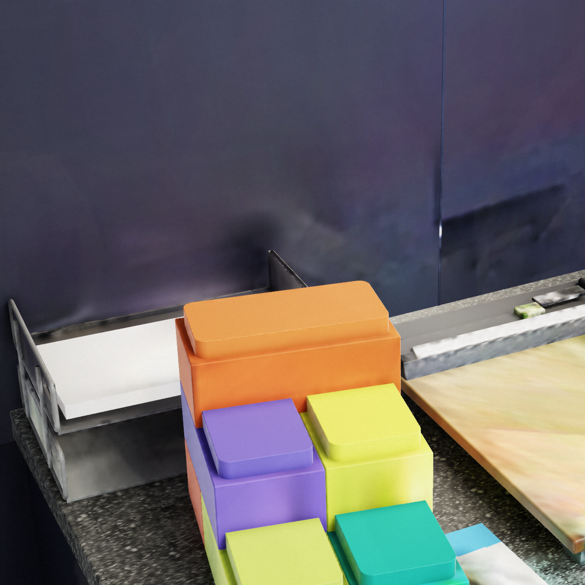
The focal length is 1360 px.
The scene depth at the purple block at x=255, y=478 is 117 centimeters.
The camera sees the orange block at x=233, y=369 at a depth of 123 centimeters.
The picture puts point x=11, y=0 at a depth of 136 centimeters.
Straight-line distance, point x=95, y=365 to the purple block at x=255, y=478: 32 centimeters.
Point x=189, y=81 lies at roughly 148 centimeters from the camera.
